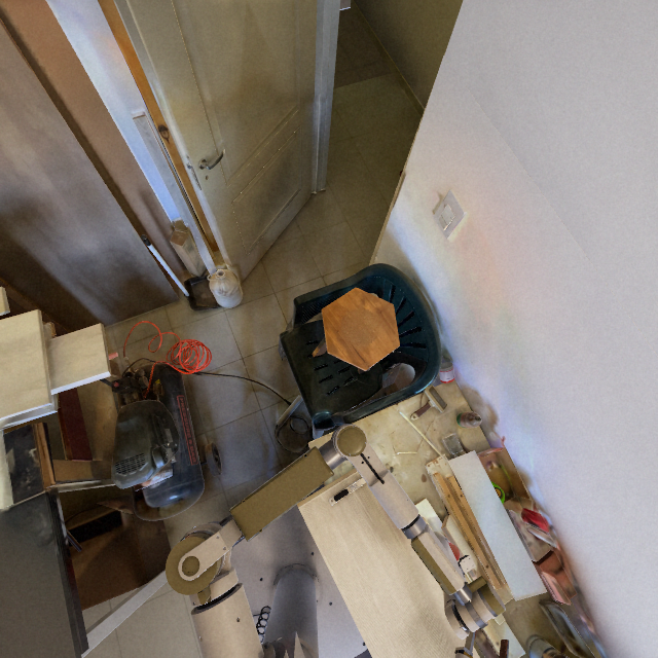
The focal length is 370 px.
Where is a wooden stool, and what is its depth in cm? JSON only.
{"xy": [345, 338], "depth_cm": 120.1}
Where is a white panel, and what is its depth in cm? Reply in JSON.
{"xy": [489, 509], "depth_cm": 117.6}
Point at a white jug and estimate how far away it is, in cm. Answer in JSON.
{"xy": [227, 295], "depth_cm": 202.8}
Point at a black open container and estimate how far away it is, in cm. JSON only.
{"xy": [200, 294], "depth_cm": 222.7}
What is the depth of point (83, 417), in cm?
156.8
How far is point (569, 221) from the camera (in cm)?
68.2
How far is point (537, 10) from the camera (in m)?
0.595
